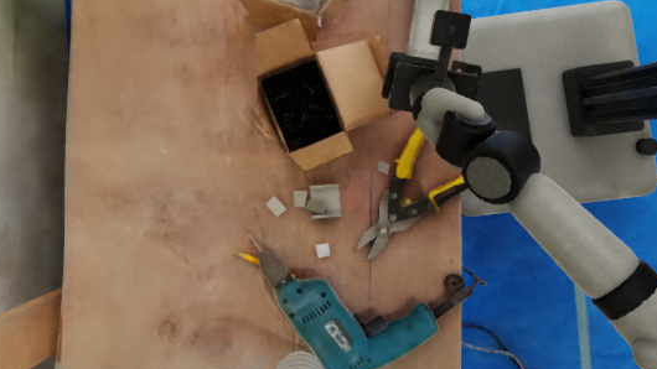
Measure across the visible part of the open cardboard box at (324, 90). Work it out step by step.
Actual size ~ 19.9 cm
Opposite edges: (297, 18), (348, 153)
Size in pixels = sqrt((348 - 297)**2 + (153 - 18)**2) = 144 px
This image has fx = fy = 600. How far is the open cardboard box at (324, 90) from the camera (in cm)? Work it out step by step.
Depth = focal length * actual size / size in pixels = 600 * 19.9 / 144 = 82.9 cm
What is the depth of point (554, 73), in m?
1.42
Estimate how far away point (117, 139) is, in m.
0.94
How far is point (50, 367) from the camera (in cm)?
139.4
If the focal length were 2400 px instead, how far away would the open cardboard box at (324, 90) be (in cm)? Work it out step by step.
Depth = focal length * actual size / size in pixels = 2400 * 19.9 / 144 = 331.7 cm
